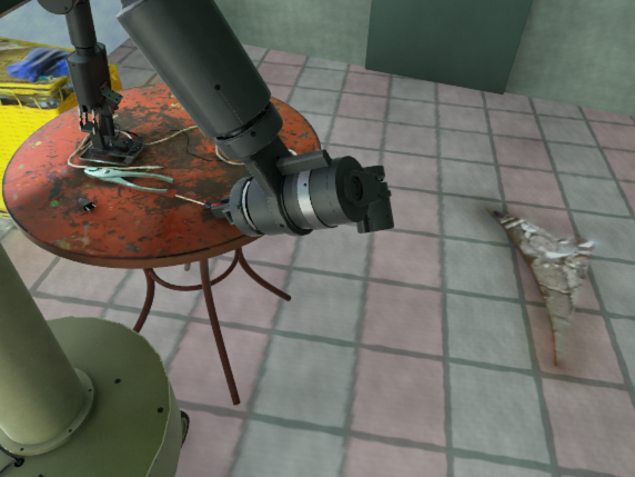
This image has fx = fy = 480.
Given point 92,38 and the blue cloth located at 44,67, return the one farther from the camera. the blue cloth located at 44,67
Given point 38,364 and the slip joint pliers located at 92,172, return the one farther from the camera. the slip joint pliers located at 92,172
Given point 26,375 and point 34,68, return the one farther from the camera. point 34,68
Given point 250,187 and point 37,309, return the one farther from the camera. point 37,309
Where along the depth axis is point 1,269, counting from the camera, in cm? 76.2cm
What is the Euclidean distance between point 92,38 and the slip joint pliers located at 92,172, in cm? 28.0cm
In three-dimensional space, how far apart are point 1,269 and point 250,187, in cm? 51.3cm
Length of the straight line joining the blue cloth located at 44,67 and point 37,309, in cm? 96.6cm
